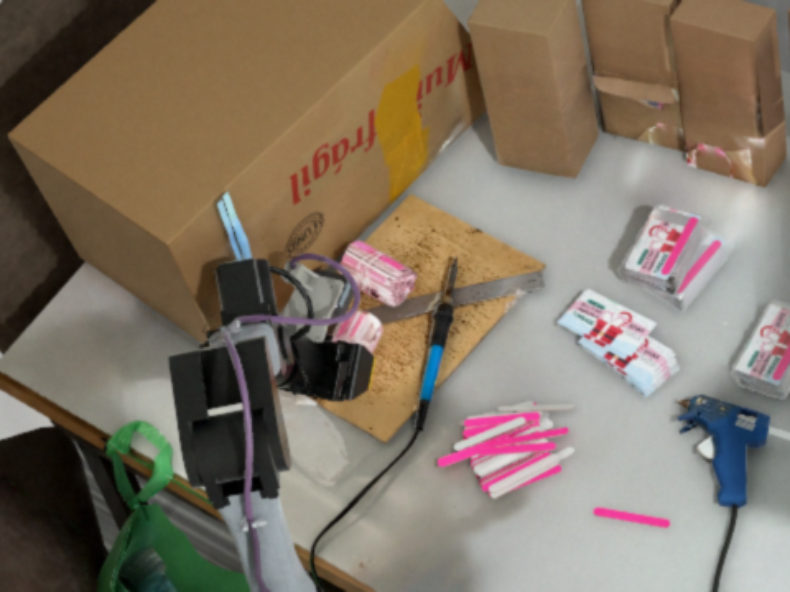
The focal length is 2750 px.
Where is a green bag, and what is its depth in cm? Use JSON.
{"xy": [139, 563], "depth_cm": 311.9}
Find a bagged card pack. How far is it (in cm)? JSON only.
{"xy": [766, 370], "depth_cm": 284.9}
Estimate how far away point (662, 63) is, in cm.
297.3
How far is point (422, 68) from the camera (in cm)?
297.5
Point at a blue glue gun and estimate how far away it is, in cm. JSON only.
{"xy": [721, 425], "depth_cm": 283.5}
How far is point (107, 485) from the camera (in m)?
3.50
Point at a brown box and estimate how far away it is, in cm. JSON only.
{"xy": [537, 114], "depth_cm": 301.3}
